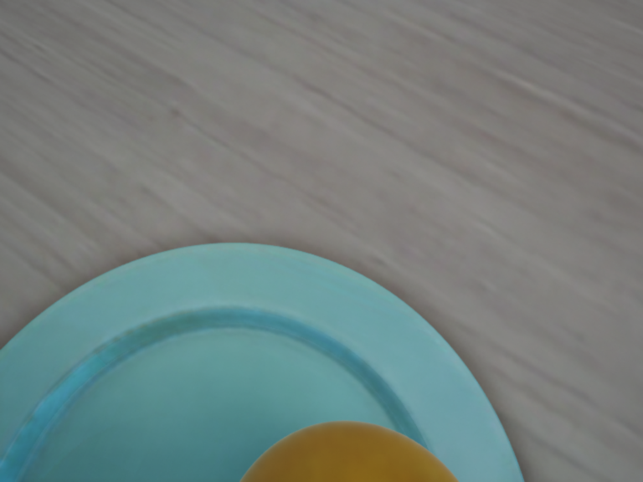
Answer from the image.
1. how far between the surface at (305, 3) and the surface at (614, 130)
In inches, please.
7
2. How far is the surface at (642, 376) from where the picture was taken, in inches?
9
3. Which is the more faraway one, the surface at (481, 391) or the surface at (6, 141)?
surface at (6, 141)
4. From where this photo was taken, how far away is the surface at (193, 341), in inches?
10
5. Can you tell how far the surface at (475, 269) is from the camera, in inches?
10
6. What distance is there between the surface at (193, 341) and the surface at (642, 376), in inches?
8
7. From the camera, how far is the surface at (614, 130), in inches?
11
